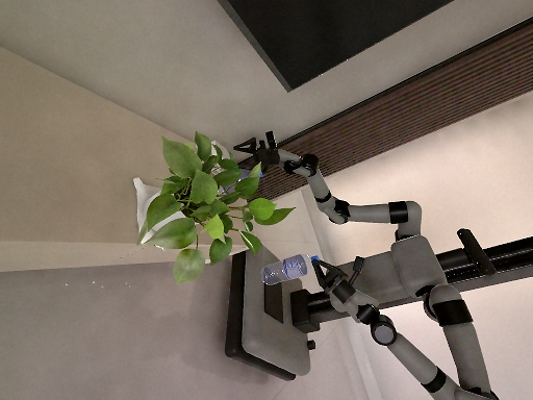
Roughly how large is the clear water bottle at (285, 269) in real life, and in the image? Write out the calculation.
True size ≈ 17.1 cm
Opposite edges: (261, 278), (311, 261)
Size in pixels = √((311 − 261)² + (278 − 261)²) = 53 px
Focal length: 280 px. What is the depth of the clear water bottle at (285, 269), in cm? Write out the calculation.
Distance = focal length × true size / size in pixels = 280 × 17.1 / 53 = 90.3 cm
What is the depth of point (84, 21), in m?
0.475
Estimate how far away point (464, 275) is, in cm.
101.8
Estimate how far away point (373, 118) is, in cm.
105.2
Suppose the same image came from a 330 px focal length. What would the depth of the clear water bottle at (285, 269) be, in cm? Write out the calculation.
Distance = focal length × true size / size in pixels = 330 × 17.1 / 53 = 106.5 cm
